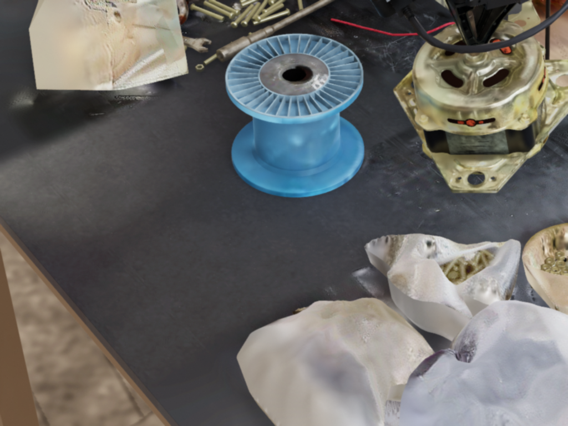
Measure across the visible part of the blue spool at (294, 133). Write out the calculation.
Real size ≈ 15.6 cm
Edges: (293, 33), (295, 197)
Apparent size = √((295 - 293)² + (197 - 33)²) = 164 px
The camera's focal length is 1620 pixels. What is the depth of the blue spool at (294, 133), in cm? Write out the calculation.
Depth = focal length × real size / apparent size = 1620 × 15.6 / 164 = 154.1 cm
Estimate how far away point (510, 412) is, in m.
1.181
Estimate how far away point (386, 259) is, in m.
1.363
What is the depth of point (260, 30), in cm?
164.5
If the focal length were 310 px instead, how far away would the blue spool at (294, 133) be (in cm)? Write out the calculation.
Depth = focal length × real size / apparent size = 310 × 15.6 / 164 = 29.5 cm
